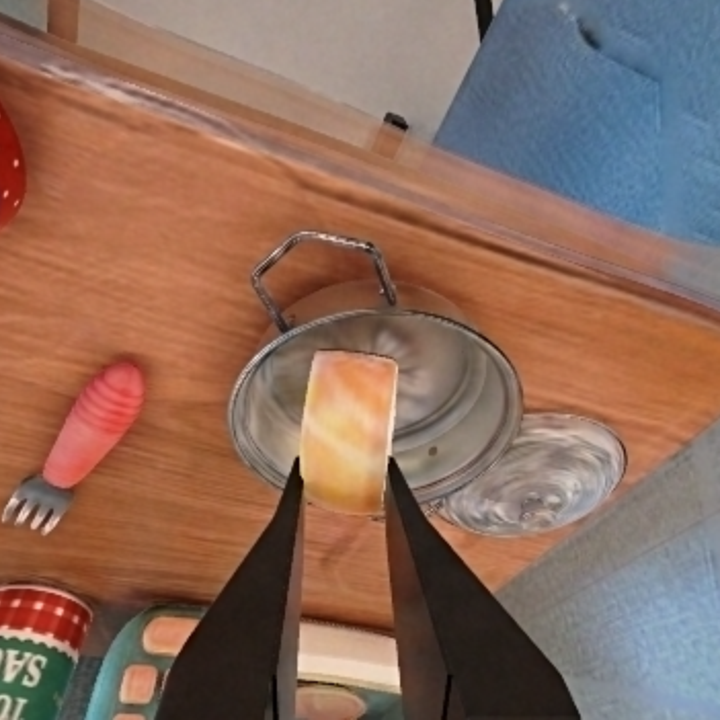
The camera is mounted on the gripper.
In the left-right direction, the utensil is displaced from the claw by 10 centimetres to the left.
